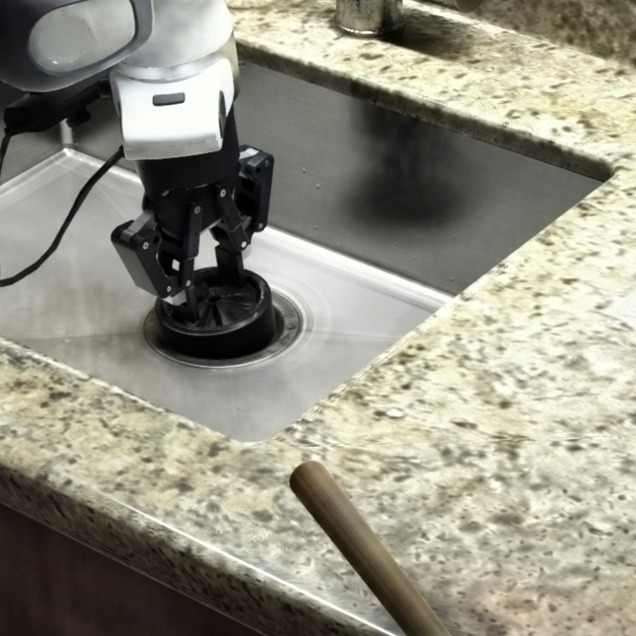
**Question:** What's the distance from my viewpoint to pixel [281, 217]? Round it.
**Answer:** 179 centimetres

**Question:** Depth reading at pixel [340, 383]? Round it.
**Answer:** 164 centimetres

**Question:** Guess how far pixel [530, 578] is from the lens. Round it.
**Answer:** 121 centimetres

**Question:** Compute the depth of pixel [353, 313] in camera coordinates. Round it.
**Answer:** 171 centimetres

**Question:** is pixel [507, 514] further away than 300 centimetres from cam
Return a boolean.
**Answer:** False

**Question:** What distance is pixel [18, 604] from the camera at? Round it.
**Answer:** 142 centimetres

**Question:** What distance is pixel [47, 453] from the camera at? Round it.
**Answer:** 131 centimetres

